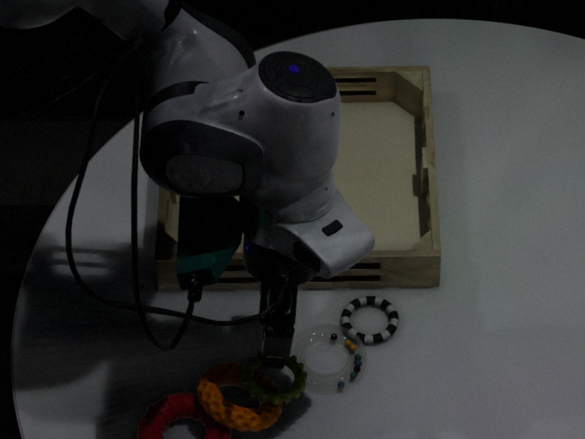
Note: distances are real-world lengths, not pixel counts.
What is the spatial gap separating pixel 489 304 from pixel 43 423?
48.0 cm

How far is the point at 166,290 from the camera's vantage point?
1.949m

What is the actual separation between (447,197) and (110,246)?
1.237 ft

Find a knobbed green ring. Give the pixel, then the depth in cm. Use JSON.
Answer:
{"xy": [257, 392], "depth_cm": 181.4}

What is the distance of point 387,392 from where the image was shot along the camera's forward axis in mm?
1858

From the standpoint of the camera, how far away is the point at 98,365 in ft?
6.202

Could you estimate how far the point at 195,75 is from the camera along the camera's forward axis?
5.375 ft

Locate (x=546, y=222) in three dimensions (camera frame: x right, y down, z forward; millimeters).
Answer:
(278, 3, 2000)

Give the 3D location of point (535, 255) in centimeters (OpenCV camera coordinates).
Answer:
(26.2, 3.9, 197.0)

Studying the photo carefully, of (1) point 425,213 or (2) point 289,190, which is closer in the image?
(2) point 289,190

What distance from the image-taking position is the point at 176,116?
63.03 inches

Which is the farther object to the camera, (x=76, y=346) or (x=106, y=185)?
(x=106, y=185)

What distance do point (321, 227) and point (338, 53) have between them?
550 mm

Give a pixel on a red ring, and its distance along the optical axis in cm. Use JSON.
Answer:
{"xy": [176, 410], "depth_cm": 182.6}

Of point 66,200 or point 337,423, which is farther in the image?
point 66,200

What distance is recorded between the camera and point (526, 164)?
2056 millimetres

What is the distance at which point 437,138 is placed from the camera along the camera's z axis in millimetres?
2086

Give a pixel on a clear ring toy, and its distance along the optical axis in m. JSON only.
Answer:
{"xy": [318, 386], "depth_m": 1.842}

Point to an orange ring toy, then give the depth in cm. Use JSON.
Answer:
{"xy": [224, 407], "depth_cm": 179.2}

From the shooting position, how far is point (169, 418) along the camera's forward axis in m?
1.824

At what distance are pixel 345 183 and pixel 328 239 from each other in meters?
0.382
